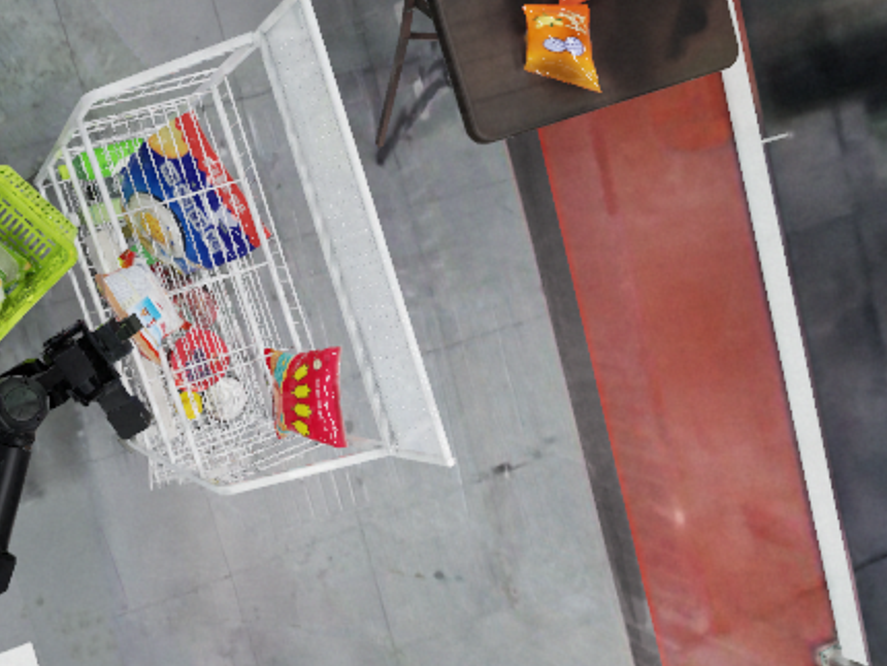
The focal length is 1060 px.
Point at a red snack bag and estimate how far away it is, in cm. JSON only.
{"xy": [310, 378], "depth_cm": 185.9}
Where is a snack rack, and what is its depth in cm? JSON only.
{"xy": [335, 190], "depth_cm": 157.3}
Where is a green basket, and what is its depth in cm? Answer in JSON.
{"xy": [11, 312], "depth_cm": 206.4}
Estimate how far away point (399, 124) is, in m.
3.03
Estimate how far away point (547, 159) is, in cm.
321.0
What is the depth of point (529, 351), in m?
3.23
